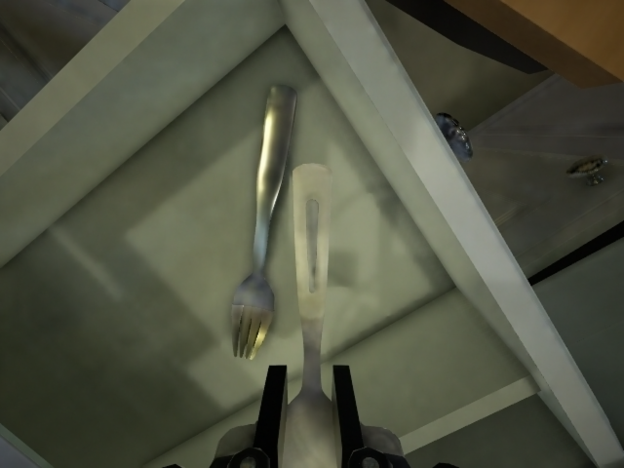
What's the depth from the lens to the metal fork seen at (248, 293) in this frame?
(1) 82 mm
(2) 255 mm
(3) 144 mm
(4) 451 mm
(2) 255 mm
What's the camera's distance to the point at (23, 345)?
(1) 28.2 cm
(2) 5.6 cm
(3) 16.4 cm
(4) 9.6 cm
(1) 28.2 cm
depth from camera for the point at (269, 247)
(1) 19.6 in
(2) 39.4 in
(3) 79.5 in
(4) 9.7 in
(4) 9.7 in
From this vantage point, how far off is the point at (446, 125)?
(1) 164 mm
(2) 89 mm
(1) 164 mm
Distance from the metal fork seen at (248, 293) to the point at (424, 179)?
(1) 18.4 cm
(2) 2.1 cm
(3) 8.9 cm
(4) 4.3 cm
(1) 18.4 cm
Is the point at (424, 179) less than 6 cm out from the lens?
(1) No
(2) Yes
(1) No
